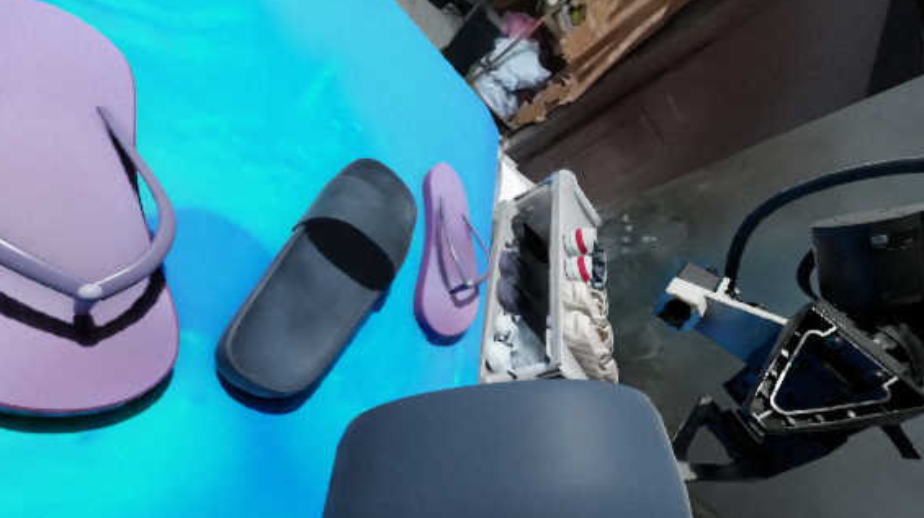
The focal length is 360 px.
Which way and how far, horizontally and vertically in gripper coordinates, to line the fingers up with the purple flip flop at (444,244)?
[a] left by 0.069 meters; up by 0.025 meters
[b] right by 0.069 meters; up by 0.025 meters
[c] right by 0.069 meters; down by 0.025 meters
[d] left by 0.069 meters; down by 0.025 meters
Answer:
d
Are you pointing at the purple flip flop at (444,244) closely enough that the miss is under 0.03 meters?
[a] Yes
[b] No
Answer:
b
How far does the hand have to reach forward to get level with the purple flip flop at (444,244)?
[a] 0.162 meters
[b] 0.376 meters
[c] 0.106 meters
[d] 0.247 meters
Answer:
b
